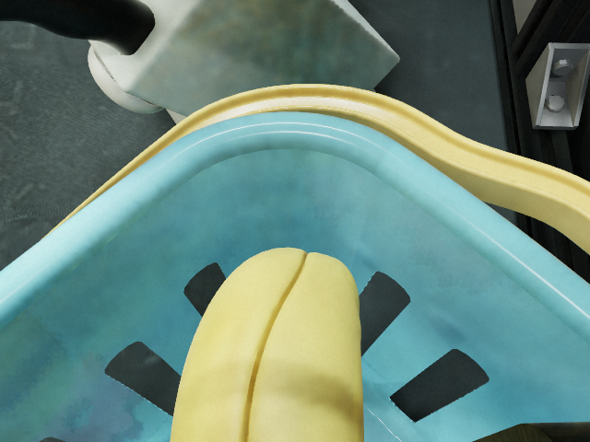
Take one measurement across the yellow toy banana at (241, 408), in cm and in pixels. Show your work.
True size ~ 3.0 cm
Edge pixels: (174, 408), (362, 408)
Size in pixels = 362 - 174 = 188 px
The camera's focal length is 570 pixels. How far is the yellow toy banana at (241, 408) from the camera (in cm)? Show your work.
Distance = focal length * true size / size in pixels = 570 * 3.0 / 188 = 9.1 cm
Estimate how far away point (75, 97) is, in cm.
29.6
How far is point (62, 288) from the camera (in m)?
0.132
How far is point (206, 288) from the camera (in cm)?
25.6
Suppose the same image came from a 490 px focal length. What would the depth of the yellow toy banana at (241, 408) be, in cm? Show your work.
Distance = focal length * true size / size in pixels = 490 * 3.0 / 188 = 7.8 cm
